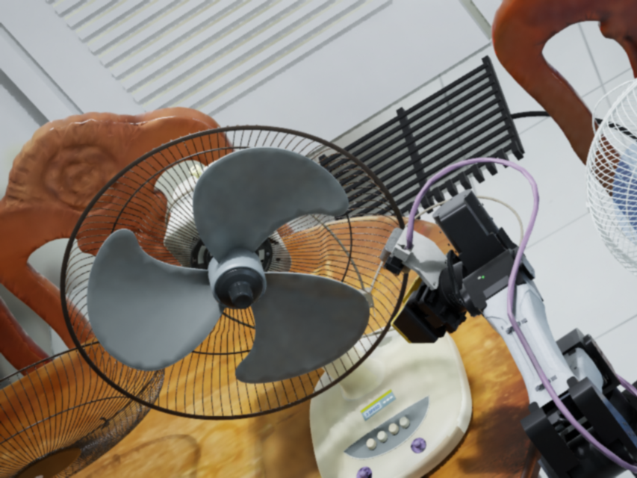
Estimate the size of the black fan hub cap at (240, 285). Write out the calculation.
True size ≈ 5.8 cm
Opposite edges: (223, 303), (255, 271)
Apparent size = sqrt((255 - 223)^2 + (303 - 271)^2) = 45 px
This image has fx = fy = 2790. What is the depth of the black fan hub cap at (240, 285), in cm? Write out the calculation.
Distance from the camera = focal length * true size / apparent size = 2790 * 5.8 / 45 = 359.6 cm
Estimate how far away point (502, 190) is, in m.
5.083
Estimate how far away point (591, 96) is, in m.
5.116
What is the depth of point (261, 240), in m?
3.427
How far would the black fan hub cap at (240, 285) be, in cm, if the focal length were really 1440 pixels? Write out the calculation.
Distance from the camera = focal length * true size / apparent size = 1440 * 5.8 / 45 = 185.6 cm
